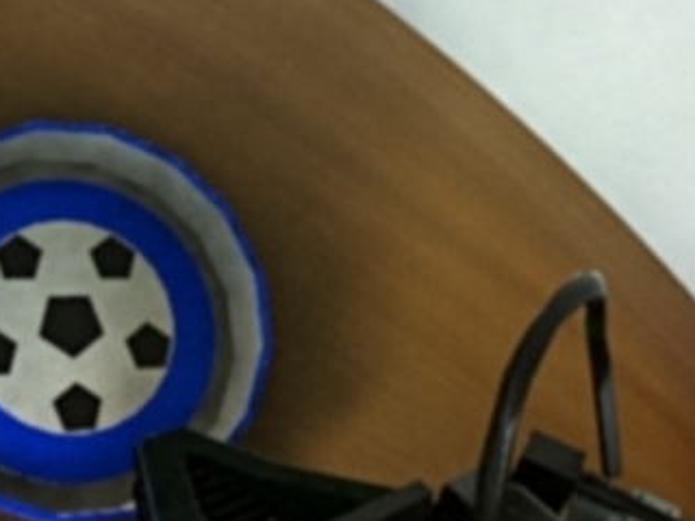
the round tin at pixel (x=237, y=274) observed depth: 0.259 m
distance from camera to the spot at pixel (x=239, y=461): 0.181 m
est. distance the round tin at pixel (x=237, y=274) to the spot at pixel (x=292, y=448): 0.068 m
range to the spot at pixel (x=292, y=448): 0.268 m
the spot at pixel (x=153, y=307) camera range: 0.245 m
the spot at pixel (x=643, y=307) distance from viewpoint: 0.434 m
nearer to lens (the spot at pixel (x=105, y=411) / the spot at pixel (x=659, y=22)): the spot at pixel (x=105, y=411)
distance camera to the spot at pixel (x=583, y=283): 0.132 m
